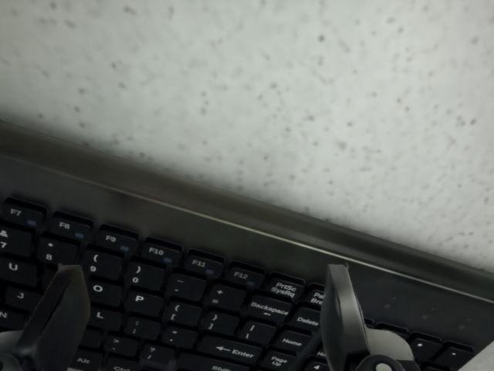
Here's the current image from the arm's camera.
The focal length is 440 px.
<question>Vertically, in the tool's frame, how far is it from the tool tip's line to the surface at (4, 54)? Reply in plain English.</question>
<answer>71 millimetres up.</answer>
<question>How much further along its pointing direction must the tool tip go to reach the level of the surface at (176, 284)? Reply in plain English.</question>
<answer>14 millimetres.</answer>
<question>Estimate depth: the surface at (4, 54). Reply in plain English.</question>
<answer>Looks like 163 millimetres.</answer>
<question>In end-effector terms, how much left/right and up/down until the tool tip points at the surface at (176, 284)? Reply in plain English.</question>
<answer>Go 15 millimetres to the left and 23 millimetres down.</answer>
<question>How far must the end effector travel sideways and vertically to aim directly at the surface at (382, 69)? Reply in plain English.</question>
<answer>Move 67 millimetres to the right and 65 millimetres up.</answer>
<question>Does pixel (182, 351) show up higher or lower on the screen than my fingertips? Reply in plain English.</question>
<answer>Pixel (182, 351) is lower in the picture.</answer>
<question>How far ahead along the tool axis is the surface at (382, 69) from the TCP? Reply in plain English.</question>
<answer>Around 35 millimetres to go.</answer>
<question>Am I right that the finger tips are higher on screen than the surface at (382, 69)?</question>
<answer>No.</answer>
